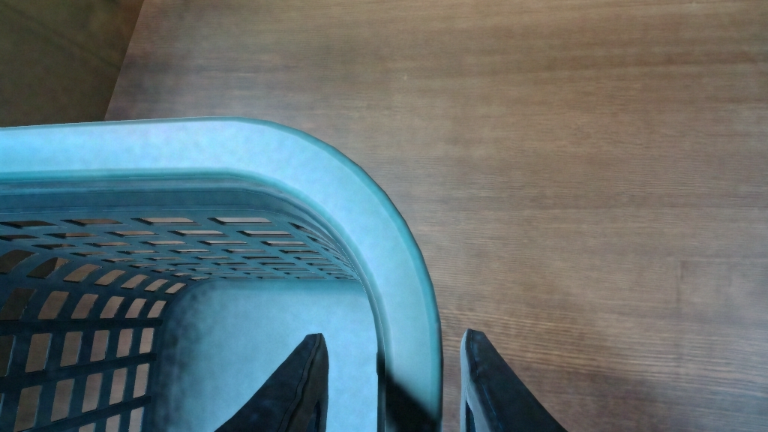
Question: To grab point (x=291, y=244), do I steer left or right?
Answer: left

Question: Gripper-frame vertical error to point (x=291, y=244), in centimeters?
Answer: 3.5 down

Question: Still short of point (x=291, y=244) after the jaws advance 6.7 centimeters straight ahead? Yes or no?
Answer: Yes

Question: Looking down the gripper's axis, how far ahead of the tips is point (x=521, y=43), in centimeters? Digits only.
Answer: 37.6

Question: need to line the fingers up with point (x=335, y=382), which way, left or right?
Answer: left

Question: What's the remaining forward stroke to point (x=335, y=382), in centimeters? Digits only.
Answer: 17.6

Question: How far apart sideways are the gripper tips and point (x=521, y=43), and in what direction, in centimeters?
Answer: 12.6 right

